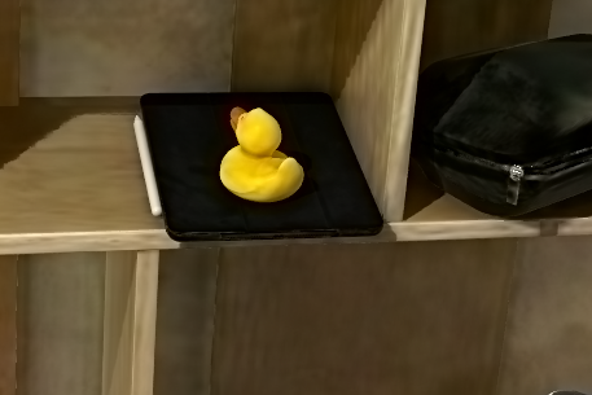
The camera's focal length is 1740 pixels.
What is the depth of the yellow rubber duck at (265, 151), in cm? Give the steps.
Physical span ≈ 7.1 cm
Endpoints: (256, 202), (272, 116)
Apparent span = √((272 − 256)² + (202 − 116)²) = 87 px
Depth = focal length × physical span ÷ apparent span = 1740 × 7.1 ÷ 87 = 142.0 cm
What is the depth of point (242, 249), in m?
1.676
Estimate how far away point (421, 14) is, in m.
1.368
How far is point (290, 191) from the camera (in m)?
1.421
